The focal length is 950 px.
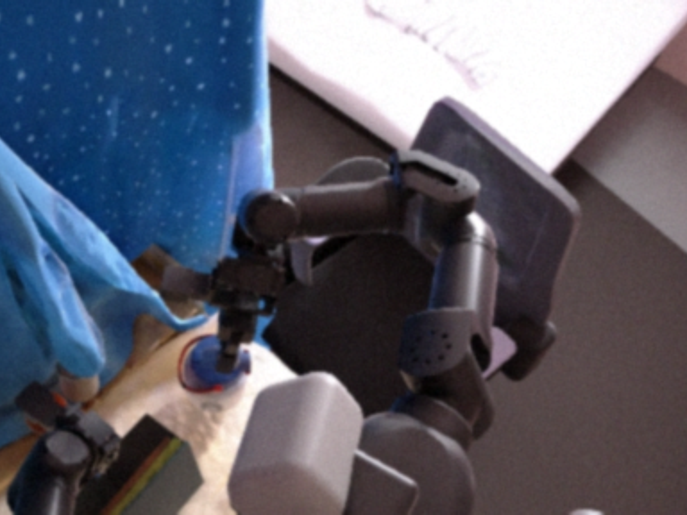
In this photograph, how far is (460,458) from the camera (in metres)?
1.066

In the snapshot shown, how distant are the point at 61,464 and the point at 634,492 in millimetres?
1758

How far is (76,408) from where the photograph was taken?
135.7 centimetres

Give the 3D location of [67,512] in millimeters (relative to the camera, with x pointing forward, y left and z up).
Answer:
(1212, 357, -329)

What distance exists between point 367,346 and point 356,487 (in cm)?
122.0

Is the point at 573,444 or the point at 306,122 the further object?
the point at 306,122

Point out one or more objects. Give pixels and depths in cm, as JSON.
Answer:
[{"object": "green book", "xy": [152, 469], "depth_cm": 149.1}]

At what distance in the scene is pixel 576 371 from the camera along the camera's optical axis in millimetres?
2712

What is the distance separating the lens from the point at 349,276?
224.9cm

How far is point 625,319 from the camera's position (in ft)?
9.291

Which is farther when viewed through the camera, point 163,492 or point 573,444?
point 573,444

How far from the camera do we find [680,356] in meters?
2.786

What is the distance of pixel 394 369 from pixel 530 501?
24.98 inches

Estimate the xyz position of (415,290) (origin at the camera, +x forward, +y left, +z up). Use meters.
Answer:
(2.252, -0.171, -0.078)

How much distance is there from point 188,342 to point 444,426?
2.168 feet

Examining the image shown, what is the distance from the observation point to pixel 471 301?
1.223 meters

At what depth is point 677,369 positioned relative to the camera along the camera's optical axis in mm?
2761

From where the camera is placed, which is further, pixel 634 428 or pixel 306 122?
pixel 306 122
